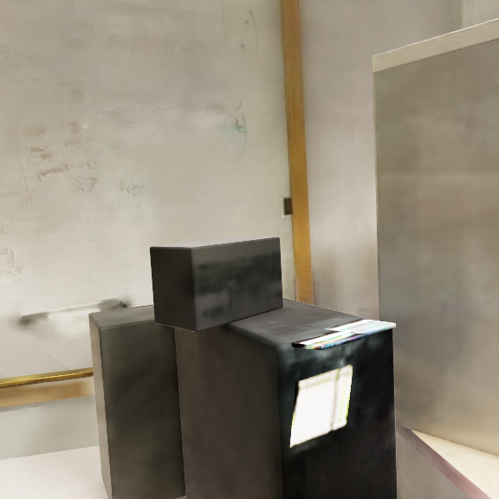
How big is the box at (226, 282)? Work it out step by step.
Actual size ≈ 21.5 cm
Edges: (152, 291), (281, 277)
Size in the image = √((281 − 152)² + (291 − 277)²) = 130 px
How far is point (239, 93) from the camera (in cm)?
126.9
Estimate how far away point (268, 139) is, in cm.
129.4
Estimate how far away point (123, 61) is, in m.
1.200
